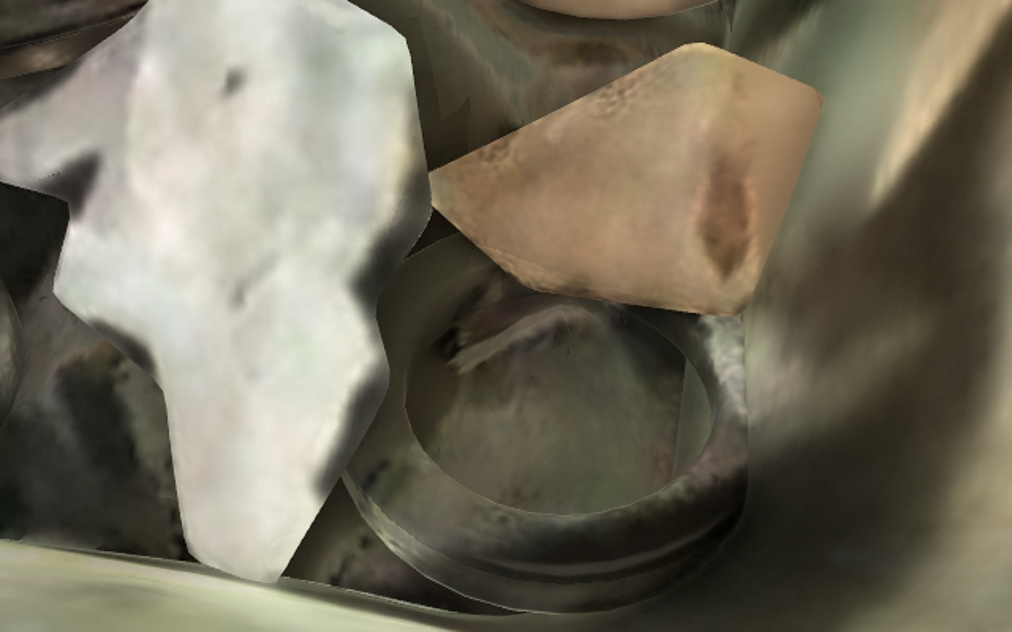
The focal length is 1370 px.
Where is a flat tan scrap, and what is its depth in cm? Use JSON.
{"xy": [620, 195], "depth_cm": 23.5}
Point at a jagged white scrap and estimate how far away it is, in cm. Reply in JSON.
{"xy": [239, 274], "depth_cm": 22.3}
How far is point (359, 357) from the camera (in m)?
0.218
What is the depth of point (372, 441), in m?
0.225
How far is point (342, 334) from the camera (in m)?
0.218
